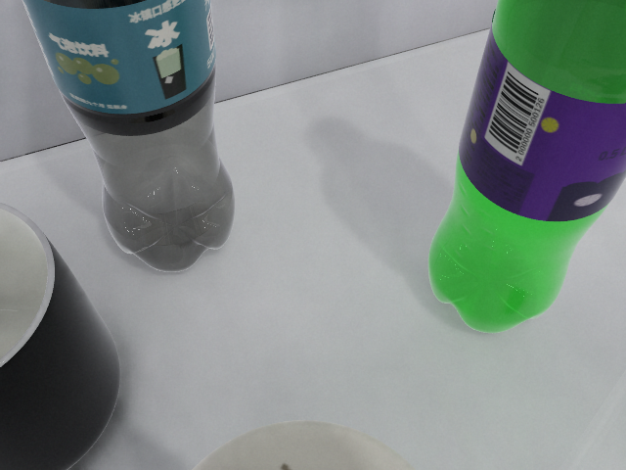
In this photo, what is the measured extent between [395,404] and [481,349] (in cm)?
5.1

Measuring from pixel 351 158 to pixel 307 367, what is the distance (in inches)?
5.14

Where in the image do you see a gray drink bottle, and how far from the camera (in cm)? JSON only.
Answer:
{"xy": [142, 148], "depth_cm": 27.3}

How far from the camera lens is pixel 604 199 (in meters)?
0.250

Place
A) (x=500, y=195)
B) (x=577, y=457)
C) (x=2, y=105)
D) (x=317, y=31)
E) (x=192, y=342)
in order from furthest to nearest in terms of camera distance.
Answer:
(x=317, y=31) → (x=2, y=105) → (x=192, y=342) → (x=577, y=457) → (x=500, y=195)

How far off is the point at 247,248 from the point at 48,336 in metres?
0.137

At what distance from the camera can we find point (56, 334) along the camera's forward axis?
24.7 centimetres

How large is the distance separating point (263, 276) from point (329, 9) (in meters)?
0.162

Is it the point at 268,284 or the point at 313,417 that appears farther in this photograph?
the point at 268,284

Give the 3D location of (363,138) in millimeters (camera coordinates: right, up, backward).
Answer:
(29, 56, -409)

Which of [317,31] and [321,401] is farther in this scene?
[317,31]

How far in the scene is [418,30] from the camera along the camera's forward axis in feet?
1.459

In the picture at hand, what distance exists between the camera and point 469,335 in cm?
33.6

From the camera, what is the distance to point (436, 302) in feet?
1.137

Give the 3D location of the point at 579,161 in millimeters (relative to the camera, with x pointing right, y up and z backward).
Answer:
(85, 24, -227)

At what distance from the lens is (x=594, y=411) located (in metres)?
0.315

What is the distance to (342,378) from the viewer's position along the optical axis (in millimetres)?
323

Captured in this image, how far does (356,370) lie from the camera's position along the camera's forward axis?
0.325m
